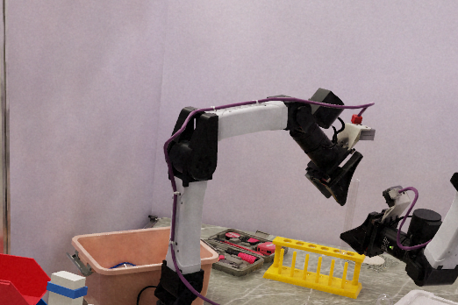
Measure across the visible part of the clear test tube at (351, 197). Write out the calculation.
Physical span ≈ 12.1 cm
Edge pixels: (346, 231), (355, 178)
Span in the image = √((355 − 346)² + (231 − 178)²) = 54 px
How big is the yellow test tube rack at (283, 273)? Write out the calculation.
Physical span ≈ 21.6 cm
Edge pixels: (274, 257), (358, 276)
Span in the image = √((358 − 274)² + (276 − 257)²) = 86 px
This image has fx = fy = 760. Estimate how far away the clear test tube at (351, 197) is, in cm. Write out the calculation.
Depth = focal length × physical span ÷ span in the image = 760 × 12.1 ÷ 54 = 170.3 cm
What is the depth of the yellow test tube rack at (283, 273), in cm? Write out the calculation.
Depth = focal length × physical span ÷ span in the image = 760 × 21.6 ÷ 86 = 190.9 cm
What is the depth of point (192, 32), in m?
2.148
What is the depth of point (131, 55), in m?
1.939
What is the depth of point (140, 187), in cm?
222.4
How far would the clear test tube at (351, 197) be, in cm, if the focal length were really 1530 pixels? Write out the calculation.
Depth = focal length × physical span ÷ span in the image = 1530 × 12.1 ÷ 54 = 342.8 cm
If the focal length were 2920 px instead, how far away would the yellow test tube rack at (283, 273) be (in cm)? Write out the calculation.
Depth = focal length × physical span ÷ span in the image = 2920 × 21.6 ÷ 86 = 733.4 cm
